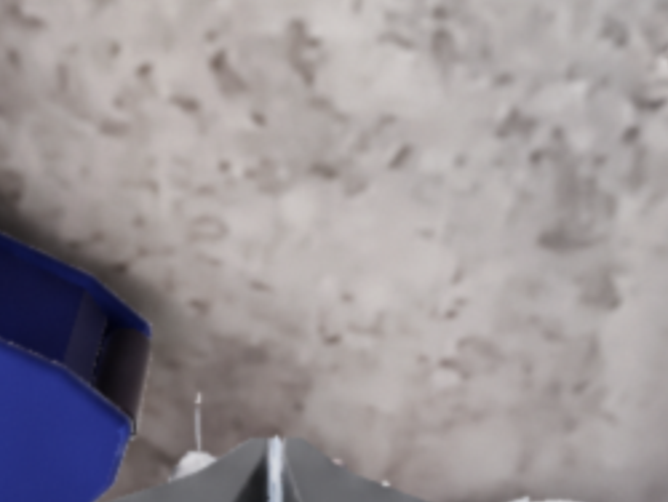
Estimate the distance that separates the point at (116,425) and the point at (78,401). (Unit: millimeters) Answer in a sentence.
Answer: The segment joining the point at (116,425) and the point at (78,401) has a length of 10 millimeters.
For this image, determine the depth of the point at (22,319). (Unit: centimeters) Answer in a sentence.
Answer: From where the picture was taken, the point at (22,319) is about 27.3 centimeters away.
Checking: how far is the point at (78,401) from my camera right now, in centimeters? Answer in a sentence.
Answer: The point at (78,401) appears at a camera distance of 26.4 centimeters.
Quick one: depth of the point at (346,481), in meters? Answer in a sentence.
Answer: Seen from the camera, the point at (346,481) lies at a depth of 0.141 meters.
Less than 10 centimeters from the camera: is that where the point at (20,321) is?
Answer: No
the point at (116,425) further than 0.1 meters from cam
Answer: Yes
